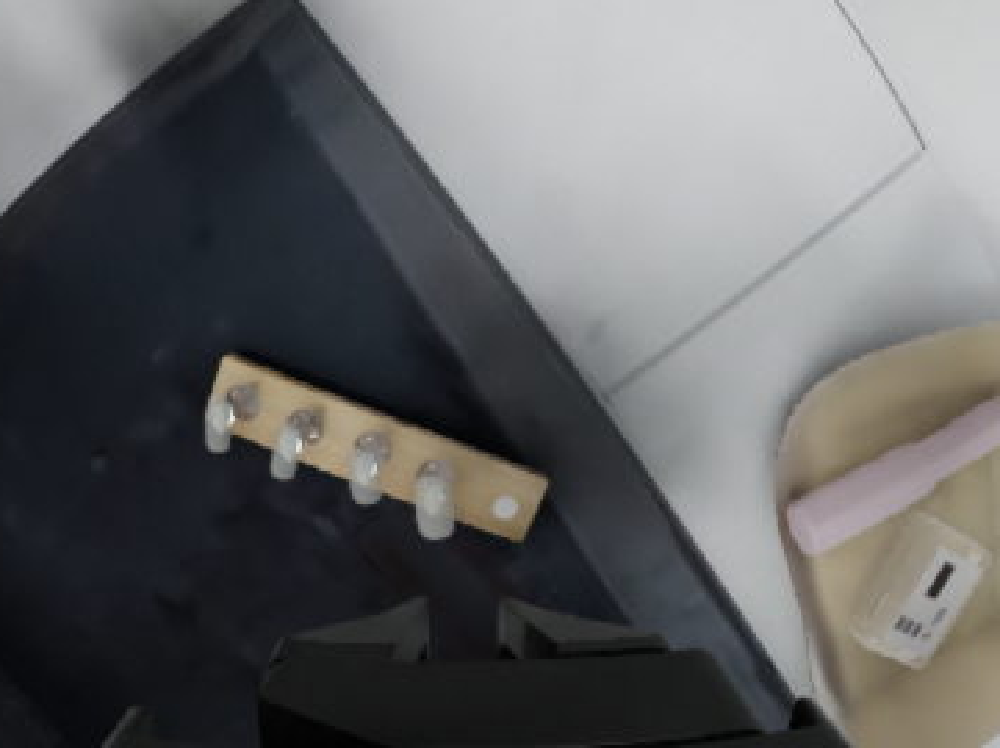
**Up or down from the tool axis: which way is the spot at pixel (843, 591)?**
down

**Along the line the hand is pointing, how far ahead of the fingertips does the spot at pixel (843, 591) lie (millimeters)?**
about 61 mm

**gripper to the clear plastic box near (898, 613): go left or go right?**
right

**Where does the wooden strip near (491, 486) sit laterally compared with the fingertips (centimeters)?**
1.0 cm to the right

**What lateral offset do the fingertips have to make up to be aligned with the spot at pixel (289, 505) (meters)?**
0.059 m to the left

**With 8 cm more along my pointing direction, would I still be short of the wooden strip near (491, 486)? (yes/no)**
no

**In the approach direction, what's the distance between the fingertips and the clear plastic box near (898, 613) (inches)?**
about 1.5 in

